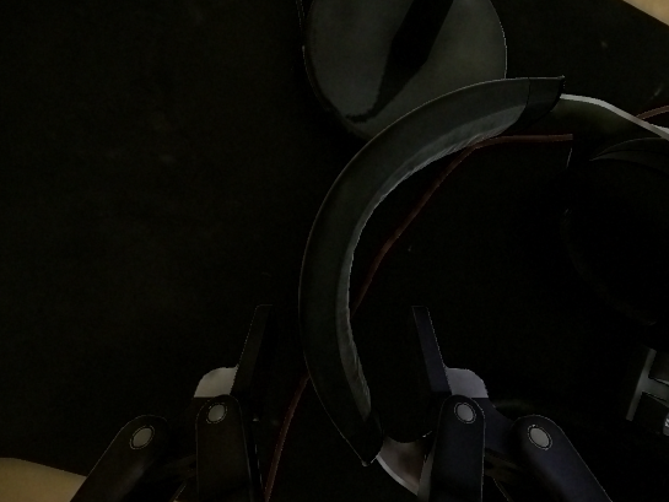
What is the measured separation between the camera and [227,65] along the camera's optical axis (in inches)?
6.73

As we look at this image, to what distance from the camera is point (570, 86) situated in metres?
0.188

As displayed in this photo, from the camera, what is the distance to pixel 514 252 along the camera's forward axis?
0.187m

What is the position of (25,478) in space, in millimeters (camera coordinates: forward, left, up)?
(172, 170, -125)

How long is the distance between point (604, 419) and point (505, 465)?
11.1cm

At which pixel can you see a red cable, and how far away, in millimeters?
(379, 255), 177 millimeters

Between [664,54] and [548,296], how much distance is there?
19.3cm

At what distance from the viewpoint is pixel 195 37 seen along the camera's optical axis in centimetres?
16.9

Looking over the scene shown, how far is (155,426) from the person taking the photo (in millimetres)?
85

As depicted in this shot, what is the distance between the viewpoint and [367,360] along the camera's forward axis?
181mm

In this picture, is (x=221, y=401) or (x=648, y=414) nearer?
(x=221, y=401)

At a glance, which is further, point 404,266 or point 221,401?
point 404,266

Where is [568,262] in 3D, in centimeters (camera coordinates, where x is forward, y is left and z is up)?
(17.4, -14.6, -0.6)

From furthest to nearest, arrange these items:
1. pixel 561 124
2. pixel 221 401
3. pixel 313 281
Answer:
pixel 561 124
pixel 313 281
pixel 221 401

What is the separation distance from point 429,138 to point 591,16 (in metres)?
0.191

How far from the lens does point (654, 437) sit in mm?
130

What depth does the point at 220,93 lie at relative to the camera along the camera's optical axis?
0.171 meters

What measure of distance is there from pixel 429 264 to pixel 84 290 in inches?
7.87
